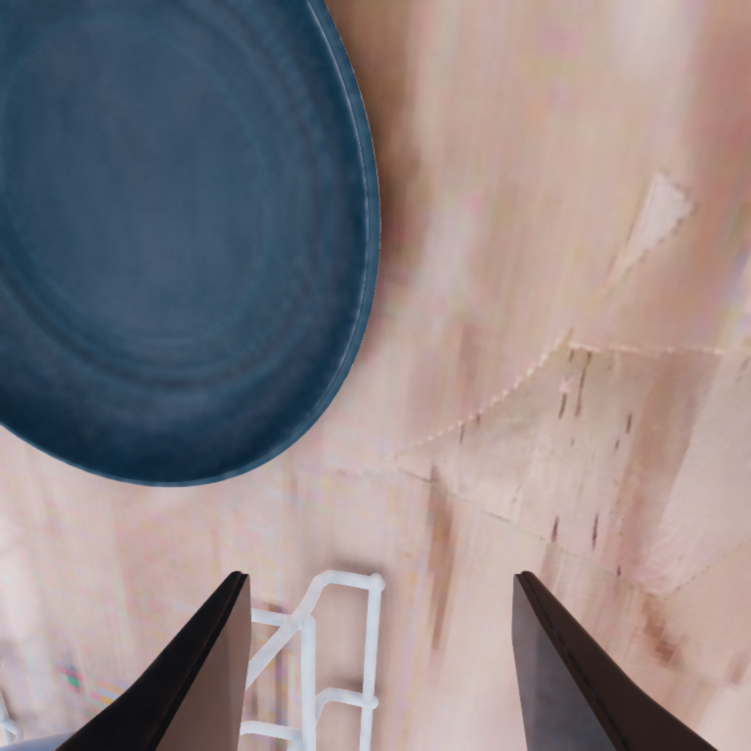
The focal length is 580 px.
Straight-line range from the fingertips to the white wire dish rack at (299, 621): 13 centimeters.
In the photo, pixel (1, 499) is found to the left of the gripper.
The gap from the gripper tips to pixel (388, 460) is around 12 centimeters.
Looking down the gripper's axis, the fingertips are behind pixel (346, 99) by 7 centimeters.
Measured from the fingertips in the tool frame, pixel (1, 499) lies 19 centimeters left, 6 centimeters down and 19 centimeters forward.
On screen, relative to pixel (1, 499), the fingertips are lower.
